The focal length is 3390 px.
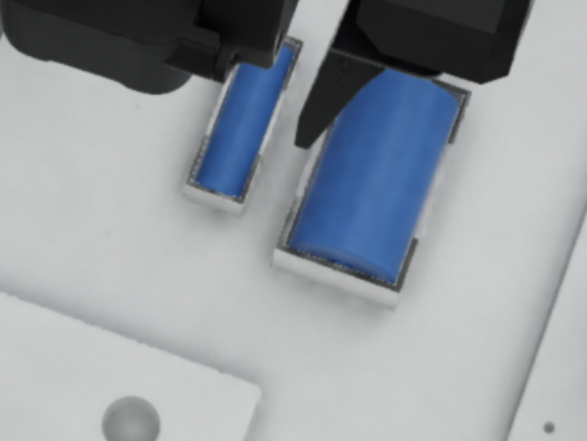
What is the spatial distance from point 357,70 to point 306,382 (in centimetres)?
16.1

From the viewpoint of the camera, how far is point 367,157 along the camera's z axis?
3.215 ft

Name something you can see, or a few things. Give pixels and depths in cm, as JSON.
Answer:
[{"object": "thin blue rod", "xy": [246, 136], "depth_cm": 99.9}]

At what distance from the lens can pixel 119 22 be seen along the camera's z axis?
769mm

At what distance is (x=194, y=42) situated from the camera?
0.768 m

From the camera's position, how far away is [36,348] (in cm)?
98.0

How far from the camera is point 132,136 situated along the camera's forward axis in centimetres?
101.3

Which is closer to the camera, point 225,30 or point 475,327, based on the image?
point 225,30

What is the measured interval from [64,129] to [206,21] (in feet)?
0.803

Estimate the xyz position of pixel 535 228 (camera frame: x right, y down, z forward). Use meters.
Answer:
(0.072, 0.002, 1.011)

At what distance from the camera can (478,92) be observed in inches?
40.22

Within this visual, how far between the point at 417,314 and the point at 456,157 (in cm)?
5.0

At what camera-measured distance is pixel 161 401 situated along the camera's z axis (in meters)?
0.978

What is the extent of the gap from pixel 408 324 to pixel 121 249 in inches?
3.45

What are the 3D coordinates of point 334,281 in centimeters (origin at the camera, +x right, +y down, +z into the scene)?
(1.2, 1.8, 99.5)

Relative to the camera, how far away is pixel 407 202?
0.982 m

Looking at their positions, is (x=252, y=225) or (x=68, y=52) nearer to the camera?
(x=68, y=52)
